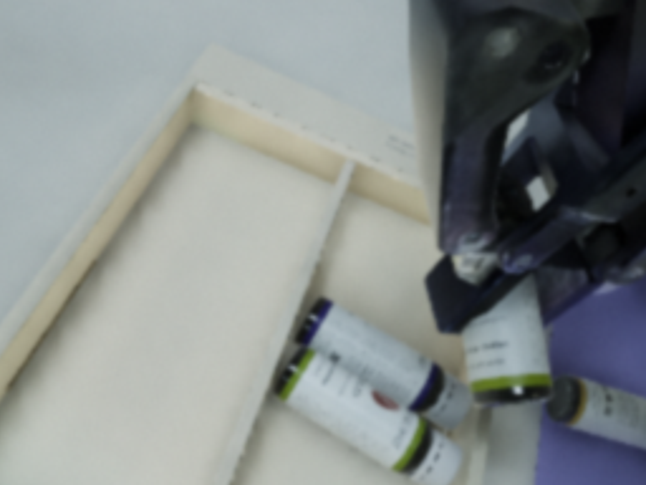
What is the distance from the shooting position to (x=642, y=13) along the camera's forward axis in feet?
0.275

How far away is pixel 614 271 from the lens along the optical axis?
5.45 inches

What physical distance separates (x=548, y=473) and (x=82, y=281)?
22.1cm

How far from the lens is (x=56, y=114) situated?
278 millimetres

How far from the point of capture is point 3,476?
0.188 metres

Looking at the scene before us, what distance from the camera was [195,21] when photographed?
342mm

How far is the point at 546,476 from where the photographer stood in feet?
0.770

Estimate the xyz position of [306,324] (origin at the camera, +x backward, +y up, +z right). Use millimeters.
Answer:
(-223, -35, -4)

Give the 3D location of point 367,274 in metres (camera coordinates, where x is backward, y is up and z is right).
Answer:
(-0.271, -0.017, 0.025)

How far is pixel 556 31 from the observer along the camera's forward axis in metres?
0.080

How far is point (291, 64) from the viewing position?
0.344m

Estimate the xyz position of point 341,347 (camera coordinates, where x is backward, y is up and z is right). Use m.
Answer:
(-0.221, -0.044, 0.010)

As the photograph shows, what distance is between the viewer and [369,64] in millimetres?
365
